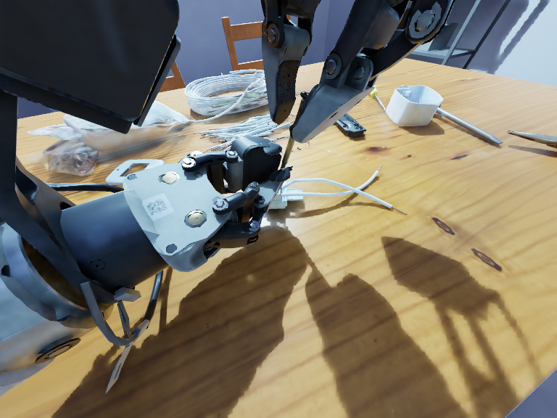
- Depth estimate for the white socket module at (x=277, y=202), please.
- 20.1 centimeters or so.
- In this image, which is closer: the point at (x=482, y=174) or the white cable coil at (x=252, y=101)?
- Pretty sure it's the point at (x=482, y=174).
- How far is it from the white cable coil at (x=252, y=101) over to the point at (x=226, y=333)?
- Approximately 44.8 centimeters.
- What is the depth value of the white socket housing box at (x=401, y=106)?
- It's roughly 31.4 centimeters from the lens.
- Determine the distance from the white socket module at (x=277, y=202) to the white socket housing box at (x=401, y=106).
- Best guess: 32.6 centimeters.
- Between the point at (x=114, y=379) and the point at (x=261, y=265), what's the distance?
- Roughly 11.9 centimeters.
- am i right that the point at (x=261, y=265) is further from camera than the point at (x=127, y=157)
Return a boolean.
- False
